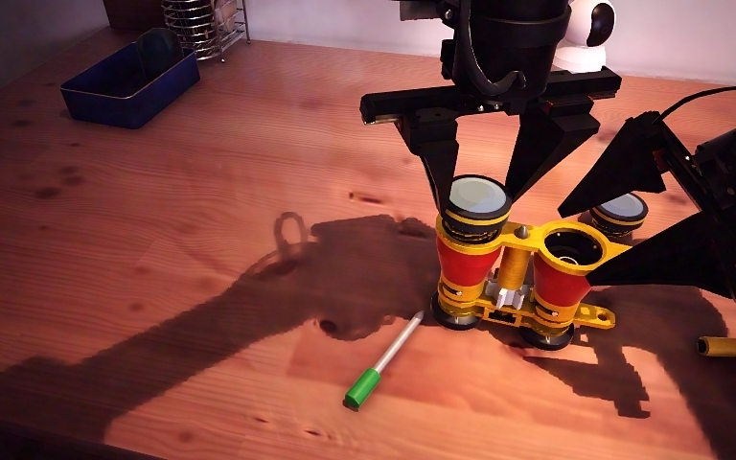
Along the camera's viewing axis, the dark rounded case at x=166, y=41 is 0.713 m out.
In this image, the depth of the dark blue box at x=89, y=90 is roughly 0.727 m.
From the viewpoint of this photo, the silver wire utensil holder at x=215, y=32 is 0.835 m away.
